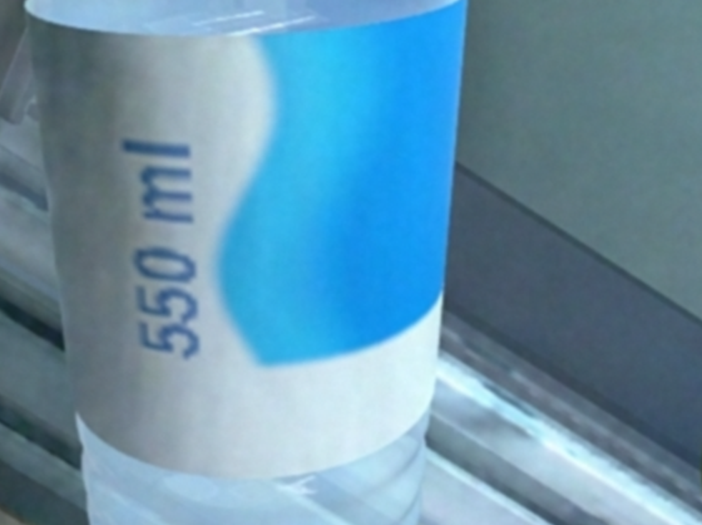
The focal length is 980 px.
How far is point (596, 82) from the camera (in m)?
0.172
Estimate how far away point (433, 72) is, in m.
0.131
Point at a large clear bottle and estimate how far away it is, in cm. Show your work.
Position in the image: (315, 258)
Edge pixels: (50, 223), (449, 223)
Size in pixels = 449 − 50 = 399 px
Actual size ≈ 5.9 cm
Depth = focal length × actual size ÷ size in pixels = 980 × 5.9 ÷ 399 = 14.5 cm
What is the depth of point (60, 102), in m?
0.134
